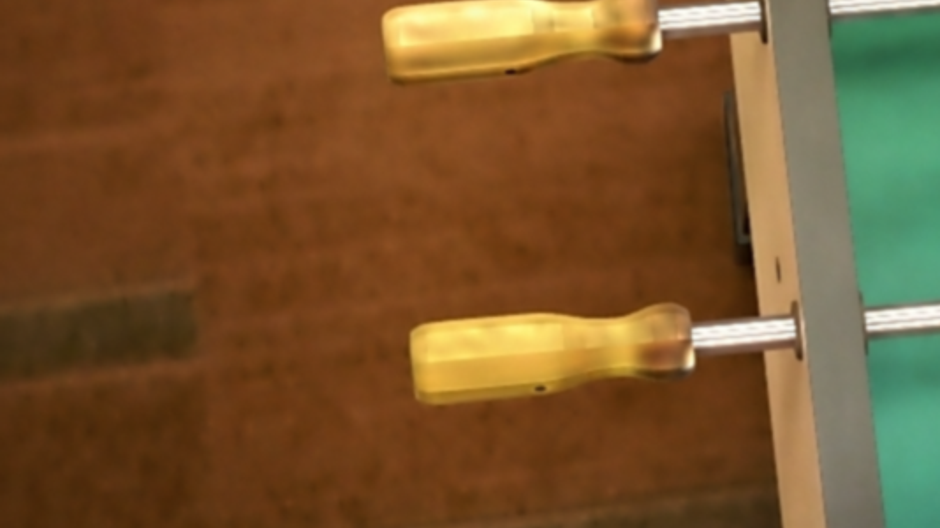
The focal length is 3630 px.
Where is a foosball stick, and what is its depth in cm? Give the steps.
Pixel: (636, 32)
Edge pixels: (383, 49), (760, 14)
Size in pixels = √((760 - 383)² + (49 - 14)²) = 379 px
Real size ≈ 17.3 cm
Depth = focal length · real size / size in pixels = 3630 · 17.3 / 379 = 165.7 cm
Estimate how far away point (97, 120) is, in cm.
251.5
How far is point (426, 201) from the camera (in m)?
2.50
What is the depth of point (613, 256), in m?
2.49
